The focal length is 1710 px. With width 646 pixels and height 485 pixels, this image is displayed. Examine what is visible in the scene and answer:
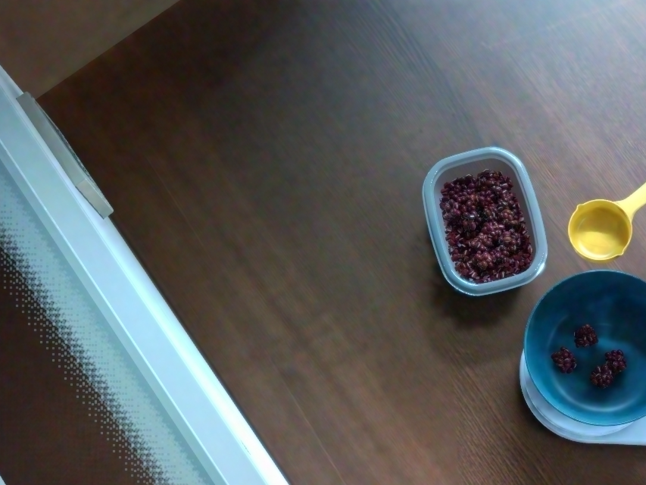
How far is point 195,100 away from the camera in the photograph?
203.5cm

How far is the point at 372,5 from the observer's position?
2.040 metres

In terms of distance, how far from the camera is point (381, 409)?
1908 mm

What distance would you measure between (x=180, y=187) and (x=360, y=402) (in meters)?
0.335

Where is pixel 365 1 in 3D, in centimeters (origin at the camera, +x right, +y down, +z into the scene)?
(5.1, -28.8, 204.3)

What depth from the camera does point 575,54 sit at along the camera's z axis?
199.3 cm

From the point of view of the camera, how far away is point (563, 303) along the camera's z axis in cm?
185.5

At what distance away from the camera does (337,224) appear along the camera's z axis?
1972 millimetres

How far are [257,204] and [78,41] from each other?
0.285 meters

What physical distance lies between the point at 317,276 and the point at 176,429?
0.480 meters

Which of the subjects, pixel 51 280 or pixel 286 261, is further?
pixel 286 261

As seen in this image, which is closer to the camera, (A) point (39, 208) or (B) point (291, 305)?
(A) point (39, 208)

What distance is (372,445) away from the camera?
189.9 cm

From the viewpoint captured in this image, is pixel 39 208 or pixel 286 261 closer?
pixel 39 208

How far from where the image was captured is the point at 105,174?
79.68 inches

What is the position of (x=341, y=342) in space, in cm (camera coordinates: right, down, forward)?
(2.1, 11.4, 193.4)

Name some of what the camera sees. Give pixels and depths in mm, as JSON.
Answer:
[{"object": "clear plastic container", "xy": [430, 189], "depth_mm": 1890}, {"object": "yellow measuring scoop", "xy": [588, 236], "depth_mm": 1771}]

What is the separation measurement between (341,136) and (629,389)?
44.7 centimetres
